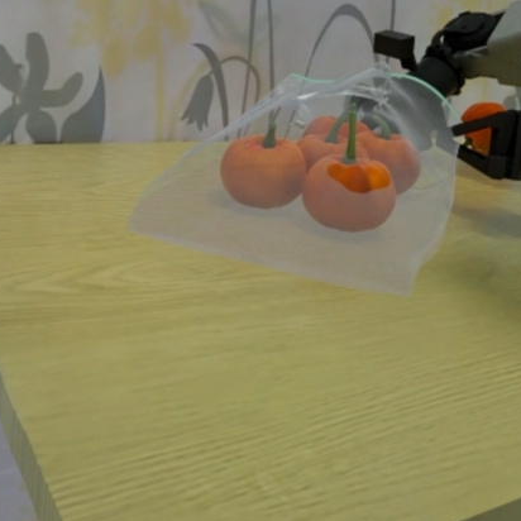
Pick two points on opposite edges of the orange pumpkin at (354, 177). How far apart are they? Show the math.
Real span ≈ 5.4 cm
Edges: (330, 176), (390, 180)
Span in the image = √((390 − 330)² + (180 − 176)²) = 60 px
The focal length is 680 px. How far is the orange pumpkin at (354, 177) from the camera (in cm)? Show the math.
Distance from the camera = focal length × real span / span in the image = 680 × 5.4 / 60 = 61.2 cm
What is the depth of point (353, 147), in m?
0.610
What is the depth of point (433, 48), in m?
0.850
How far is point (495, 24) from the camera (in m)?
0.845
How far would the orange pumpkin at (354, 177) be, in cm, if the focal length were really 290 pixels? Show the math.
Distance from the camera = focal length × real span / span in the image = 290 × 5.4 / 60 = 26.1 cm
